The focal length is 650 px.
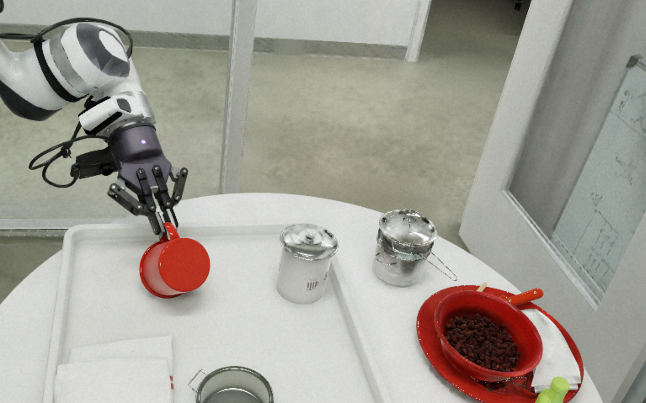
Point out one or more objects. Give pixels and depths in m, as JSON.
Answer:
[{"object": "white mug", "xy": [299, 277], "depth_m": 1.022}, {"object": "red bowl", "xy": [485, 308], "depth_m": 1.052}, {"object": "small silver lid", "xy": [312, 242], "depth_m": 1.015}, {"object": "red mug", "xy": [157, 273], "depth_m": 0.945}]

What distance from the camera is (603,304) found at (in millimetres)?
1778

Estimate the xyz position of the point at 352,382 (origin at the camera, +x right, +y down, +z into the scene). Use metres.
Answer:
(0.042, 0.257, 0.940)

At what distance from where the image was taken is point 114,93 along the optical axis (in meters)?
0.99

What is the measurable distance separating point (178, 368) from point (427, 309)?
1.324 ft

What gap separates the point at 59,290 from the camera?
37.94 inches

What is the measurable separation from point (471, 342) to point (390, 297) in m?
0.17

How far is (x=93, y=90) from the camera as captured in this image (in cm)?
96.8

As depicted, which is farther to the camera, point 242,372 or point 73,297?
point 73,297

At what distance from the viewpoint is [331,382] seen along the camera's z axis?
0.93m

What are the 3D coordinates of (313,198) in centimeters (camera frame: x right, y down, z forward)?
(-1.9, -0.7, 132.0)

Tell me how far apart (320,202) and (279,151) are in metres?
1.63

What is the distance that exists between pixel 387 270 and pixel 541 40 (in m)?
1.23

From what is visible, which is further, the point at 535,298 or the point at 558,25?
the point at 558,25

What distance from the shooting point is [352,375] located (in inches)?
37.42

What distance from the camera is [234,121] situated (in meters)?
2.06

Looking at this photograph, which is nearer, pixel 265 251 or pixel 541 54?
pixel 265 251

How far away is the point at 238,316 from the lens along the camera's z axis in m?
1.01
